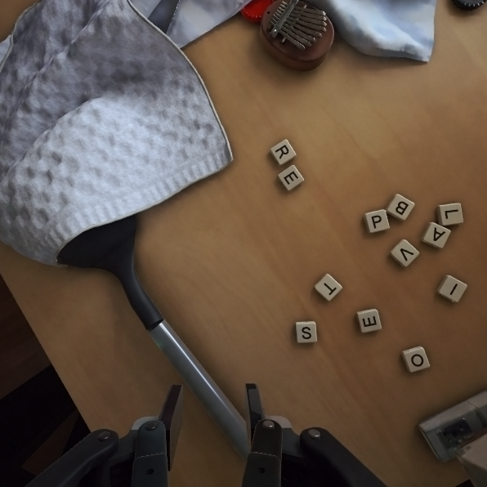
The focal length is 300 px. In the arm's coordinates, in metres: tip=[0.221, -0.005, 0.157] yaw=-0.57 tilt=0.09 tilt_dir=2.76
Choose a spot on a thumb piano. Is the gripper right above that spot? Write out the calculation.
Thumb piano: pixel (297, 20)
Spot straight below the gripper: (229, 331)
Offset right in the picture ~ 0.061 m
Offset up in the picture ~ 0.286 m
Picture right, in the arm's axes = (cos(yaw), sin(yaw)) = (cos(-0.57), sin(-0.57)) = (0.842, -0.540)
Picture up, in the arm's axes = (-sin(yaw), cos(yaw)) = (0.540, 0.842)
Move = offset right * picture right + offset up * picture up = 0.061 * (0.842, -0.540) + 0.286 * (0.540, 0.842) = (0.206, 0.208) m
Goal = tip + move = (0.221, -0.005) + (0.206, 0.208) = (0.427, 0.203) m
Distance to move = sqrt(0.206**2 + 0.208**2) = 0.293 m
Lined up (within 0.02 m)? 0.293 >= 0.02, so no
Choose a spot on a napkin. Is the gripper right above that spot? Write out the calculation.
Napkin: pixel (194, 18)
Spot straight below the gripper: (229, 331)
Offset right in the picture ~ -0.036 m
Offset up in the picture ~ 0.308 m
Picture right, in the arm's axes = (cos(yaw), sin(yaw)) = (cos(-0.57), sin(-0.57)) = (0.842, -0.540)
Picture up, in the arm's axes = (-sin(yaw), cos(yaw)) = (0.540, 0.842)
Move = offset right * picture right + offset up * picture up = -0.036 * (0.842, -0.540) + 0.308 * (0.540, 0.842) = (0.136, 0.279) m
Goal = tip + move = (0.221, -0.005) + (0.136, 0.279) = (0.357, 0.274) m
Distance to move = sqrt(0.136**2 + 0.279**2) = 0.310 m
Lined up (within 0.02 m)? 0.310 >= 0.02, so no
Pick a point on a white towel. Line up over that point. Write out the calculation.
White towel: pixel (70, 124)
Spot straight below the gripper: (229, 331)
Offset right in the picture ~ -0.136 m
Offset up in the picture ~ 0.190 m
Picture right, in the arm's axes = (cos(yaw), sin(yaw)) = (cos(-0.57), sin(-0.57)) = (0.842, -0.540)
Picture up, in the arm's axes = (-sin(yaw), cos(yaw)) = (0.540, 0.842)
Move = offset right * picture right + offset up * picture up = -0.136 * (0.842, -0.540) + 0.190 * (0.540, 0.842) = (-0.012, 0.233) m
Goal = tip + move = (0.221, -0.005) + (-0.012, 0.233) = (0.209, 0.228) m
Distance to move = sqrt((-0.012)**2 + 0.233**2) = 0.233 m
Already lined up (within 0.02 m)? 0.233 >= 0.02, so no
